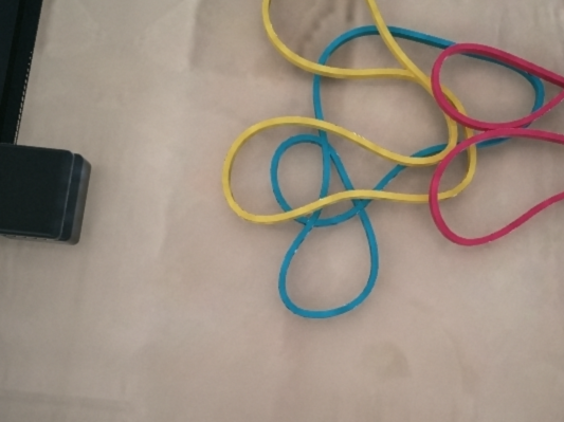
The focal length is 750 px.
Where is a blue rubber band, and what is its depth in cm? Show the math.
Position in the image: (309, 221)
Opposite edges: (328, 217), (328, 317)
Span in the image = 317 - 217 = 100 px
True span ~ 2.8 cm
Distance = focal length * true span / span in the image = 750 * 2.8 / 100 = 21.0 cm
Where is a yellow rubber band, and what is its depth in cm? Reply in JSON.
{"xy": [258, 220], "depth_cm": 21.3}
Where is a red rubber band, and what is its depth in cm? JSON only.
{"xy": [512, 126], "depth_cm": 21.9}
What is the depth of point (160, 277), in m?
0.215
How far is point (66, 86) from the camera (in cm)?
22.4
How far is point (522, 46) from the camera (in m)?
0.233
